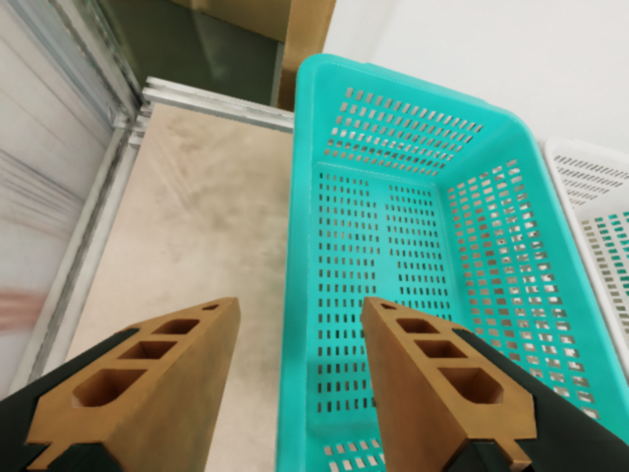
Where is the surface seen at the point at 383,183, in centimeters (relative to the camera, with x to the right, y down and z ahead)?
(9.5, -7.2, 29.5)

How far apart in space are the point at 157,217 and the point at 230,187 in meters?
0.076

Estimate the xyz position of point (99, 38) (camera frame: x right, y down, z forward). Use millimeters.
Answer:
(-197, -181, 198)

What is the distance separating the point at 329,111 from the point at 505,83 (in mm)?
295

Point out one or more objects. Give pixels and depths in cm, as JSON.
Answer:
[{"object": "teal plastic basket", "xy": [319, 110], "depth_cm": 21.5}, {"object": "white plastic basket", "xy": [610, 157], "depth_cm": 27.2}]

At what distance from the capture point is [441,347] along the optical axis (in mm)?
63

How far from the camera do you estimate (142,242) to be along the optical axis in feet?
0.662

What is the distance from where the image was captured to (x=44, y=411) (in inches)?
1.52

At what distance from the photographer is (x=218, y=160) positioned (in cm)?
24.6

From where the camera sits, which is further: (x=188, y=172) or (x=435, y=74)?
(x=435, y=74)

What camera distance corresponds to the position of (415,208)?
0.299 metres

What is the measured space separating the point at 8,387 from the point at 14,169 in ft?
0.630

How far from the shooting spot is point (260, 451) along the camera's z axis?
0.179m

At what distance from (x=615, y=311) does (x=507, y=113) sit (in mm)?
353

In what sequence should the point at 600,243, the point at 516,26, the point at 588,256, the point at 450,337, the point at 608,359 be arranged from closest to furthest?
the point at 450,337 → the point at 608,359 → the point at 588,256 → the point at 516,26 → the point at 600,243

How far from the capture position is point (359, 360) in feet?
0.713

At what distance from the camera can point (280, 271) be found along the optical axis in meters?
0.227

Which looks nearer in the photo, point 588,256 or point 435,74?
point 588,256
